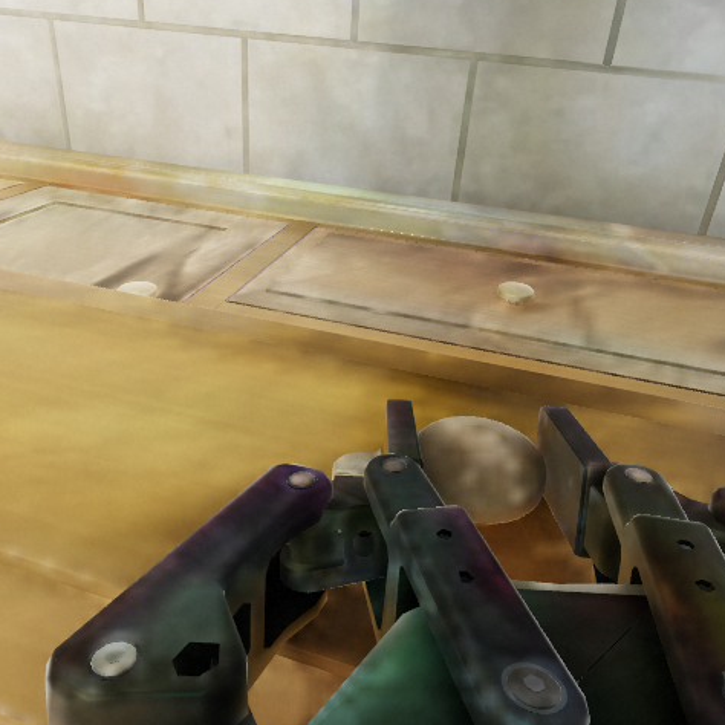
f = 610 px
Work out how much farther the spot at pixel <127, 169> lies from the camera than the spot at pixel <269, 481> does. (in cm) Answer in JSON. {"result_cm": 76.2}
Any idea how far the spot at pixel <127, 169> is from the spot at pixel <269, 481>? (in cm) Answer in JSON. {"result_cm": 88.2}
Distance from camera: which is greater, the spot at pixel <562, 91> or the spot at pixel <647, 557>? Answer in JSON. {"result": "spot at pixel <562, 91>"}
